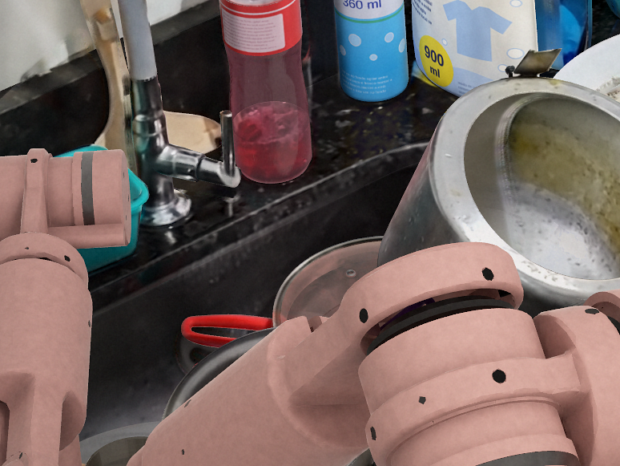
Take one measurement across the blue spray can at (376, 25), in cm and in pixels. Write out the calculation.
Physical size ≈ 5.5 cm
Endpoints: (335, 28), (405, 23)
Apparent size = √((405 − 335)² + (28 − 23)²) = 70 px
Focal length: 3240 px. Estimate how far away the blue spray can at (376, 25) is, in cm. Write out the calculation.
Distance from the camera = focal length × physical size / apparent size = 3240 × 5.5 / 70 = 254.6 cm
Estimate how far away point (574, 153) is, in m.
2.39
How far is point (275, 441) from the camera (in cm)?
154.1
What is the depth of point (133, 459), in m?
1.64
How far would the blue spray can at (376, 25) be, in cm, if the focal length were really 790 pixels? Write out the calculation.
Distance from the camera = focal length × physical size / apparent size = 790 × 5.5 / 70 = 62.1 cm
